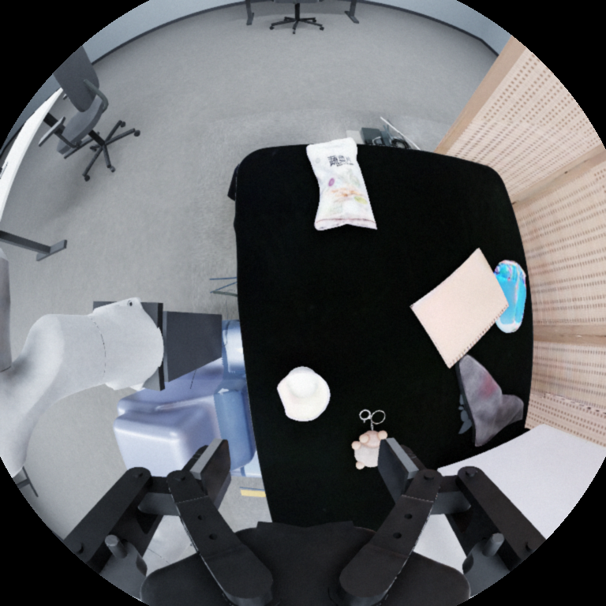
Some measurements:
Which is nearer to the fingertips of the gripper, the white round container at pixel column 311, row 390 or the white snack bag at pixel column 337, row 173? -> The white round container.
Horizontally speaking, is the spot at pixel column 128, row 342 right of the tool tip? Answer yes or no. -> No.
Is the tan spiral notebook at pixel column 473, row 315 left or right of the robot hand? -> Right.
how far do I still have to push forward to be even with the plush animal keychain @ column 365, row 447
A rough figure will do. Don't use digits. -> Twenty-four centimetres.
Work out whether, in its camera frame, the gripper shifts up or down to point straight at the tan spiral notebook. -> Up.
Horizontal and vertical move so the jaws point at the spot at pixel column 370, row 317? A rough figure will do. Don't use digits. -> Right twelve centimetres, then up eight centimetres.
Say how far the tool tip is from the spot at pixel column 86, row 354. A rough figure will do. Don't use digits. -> Twenty-nine centimetres.
